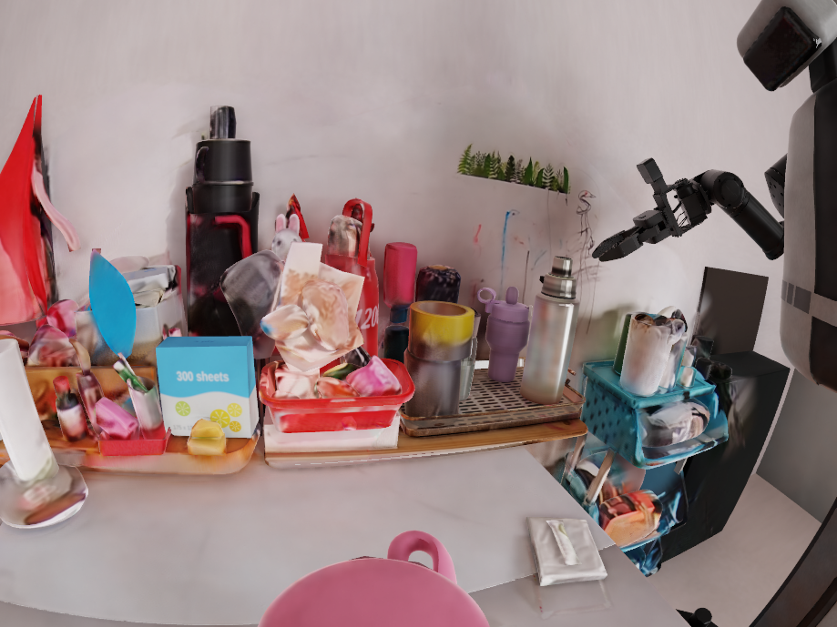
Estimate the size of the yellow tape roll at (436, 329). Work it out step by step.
Actual span ≈ 10.0 cm
Edge pixels: (409, 329), (472, 332)
Apparent span = sqrt((472 - 409)^2 + (332 - 329)^2) = 63 px
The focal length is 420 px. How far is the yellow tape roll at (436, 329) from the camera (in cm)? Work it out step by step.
Depth = focal length * actual span / apparent span = 420 * 10.0 / 63 = 66.7 cm
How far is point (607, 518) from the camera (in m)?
0.873
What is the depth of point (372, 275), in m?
0.660
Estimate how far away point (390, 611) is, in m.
0.098
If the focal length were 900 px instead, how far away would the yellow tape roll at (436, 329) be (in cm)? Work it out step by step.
Depth = focal length * actual span / apparent span = 900 * 10.0 / 63 = 142.9 cm
